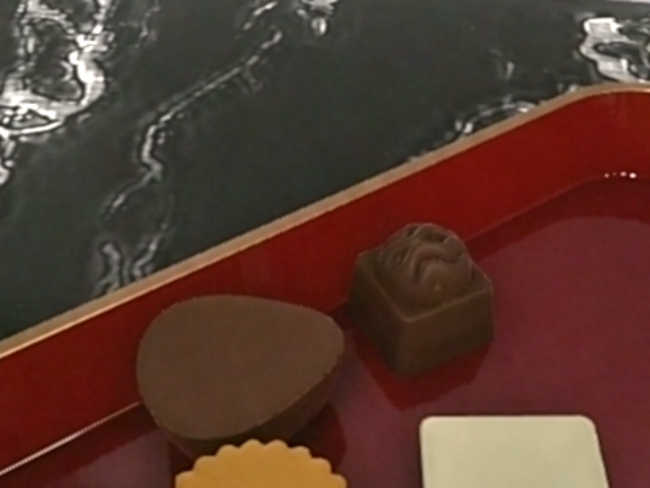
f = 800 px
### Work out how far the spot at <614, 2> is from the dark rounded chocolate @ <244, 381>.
Straight line: 191 mm.

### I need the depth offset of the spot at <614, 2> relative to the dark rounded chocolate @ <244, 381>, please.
Depth difference is 129 mm.

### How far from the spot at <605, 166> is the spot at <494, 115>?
They're about 37 mm apart.

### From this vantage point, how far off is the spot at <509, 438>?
Roughly 119 mm from the viewpoint.

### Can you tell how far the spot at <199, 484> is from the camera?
111 mm from the camera.

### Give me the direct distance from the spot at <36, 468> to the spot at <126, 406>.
roughly 18 mm

